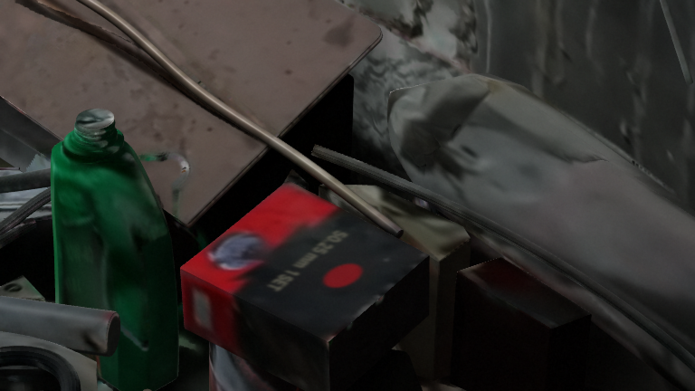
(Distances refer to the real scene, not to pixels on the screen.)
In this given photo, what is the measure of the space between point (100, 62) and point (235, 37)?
105mm

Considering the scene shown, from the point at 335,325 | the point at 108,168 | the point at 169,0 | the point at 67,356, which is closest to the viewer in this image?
the point at 67,356

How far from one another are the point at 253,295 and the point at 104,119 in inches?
7.28

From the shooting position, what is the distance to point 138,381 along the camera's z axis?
5.957 ft

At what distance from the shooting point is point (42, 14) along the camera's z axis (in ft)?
6.345

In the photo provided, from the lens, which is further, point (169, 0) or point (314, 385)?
point (169, 0)

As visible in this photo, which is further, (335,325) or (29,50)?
(29,50)

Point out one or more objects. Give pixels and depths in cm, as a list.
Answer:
- grey cable (343, 158): 181.3 cm
- long thin tube (139, 41): 186.0 cm

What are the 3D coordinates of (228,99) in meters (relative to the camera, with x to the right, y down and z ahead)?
(-0.086, -0.069, 1.833)

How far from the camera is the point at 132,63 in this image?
1.879 m

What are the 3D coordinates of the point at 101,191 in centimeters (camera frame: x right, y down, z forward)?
(-17.0, -0.3, 175.7)

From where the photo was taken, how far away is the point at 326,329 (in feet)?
5.406

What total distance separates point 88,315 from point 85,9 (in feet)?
1.413

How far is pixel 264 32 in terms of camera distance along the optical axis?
6.103ft

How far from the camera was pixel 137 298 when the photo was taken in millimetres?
1776

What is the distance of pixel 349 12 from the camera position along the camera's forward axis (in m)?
1.848

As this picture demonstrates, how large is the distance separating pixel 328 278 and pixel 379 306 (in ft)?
0.130

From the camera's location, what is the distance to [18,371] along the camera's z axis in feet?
4.923
